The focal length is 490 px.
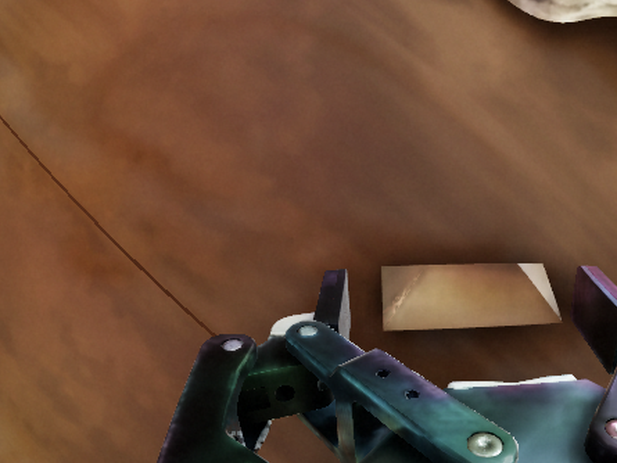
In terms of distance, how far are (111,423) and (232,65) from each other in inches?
6.45

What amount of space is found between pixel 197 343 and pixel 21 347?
99 millimetres

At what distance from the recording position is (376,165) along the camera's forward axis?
186 millimetres

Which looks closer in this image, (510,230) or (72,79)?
(510,230)

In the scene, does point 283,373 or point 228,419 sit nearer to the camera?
point 228,419

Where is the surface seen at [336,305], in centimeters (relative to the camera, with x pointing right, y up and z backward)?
(0.8, -2.1, -13.5)

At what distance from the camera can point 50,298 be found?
0.21 m

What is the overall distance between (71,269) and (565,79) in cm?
22.9

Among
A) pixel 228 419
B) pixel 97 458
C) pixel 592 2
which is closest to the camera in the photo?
pixel 228 419

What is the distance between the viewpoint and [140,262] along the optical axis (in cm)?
20.0

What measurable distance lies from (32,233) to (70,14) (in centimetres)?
11.1

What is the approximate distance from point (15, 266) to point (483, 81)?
0.23 metres

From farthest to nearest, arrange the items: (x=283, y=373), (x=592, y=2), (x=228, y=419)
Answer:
1. (x=592, y=2)
2. (x=283, y=373)
3. (x=228, y=419)

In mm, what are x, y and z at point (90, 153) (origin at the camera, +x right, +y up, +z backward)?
(-100, 37, -208)

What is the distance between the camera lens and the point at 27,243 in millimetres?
212

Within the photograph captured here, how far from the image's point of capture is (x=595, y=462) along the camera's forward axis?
0.07m

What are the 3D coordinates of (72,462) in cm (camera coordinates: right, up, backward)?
(-11.9, -10.6, -20.1)

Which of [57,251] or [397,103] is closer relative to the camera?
[397,103]

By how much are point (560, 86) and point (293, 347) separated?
15.2 cm

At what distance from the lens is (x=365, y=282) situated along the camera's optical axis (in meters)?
0.18

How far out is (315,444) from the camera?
183 mm

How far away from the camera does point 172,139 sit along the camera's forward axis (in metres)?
0.20

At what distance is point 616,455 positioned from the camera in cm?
6.3
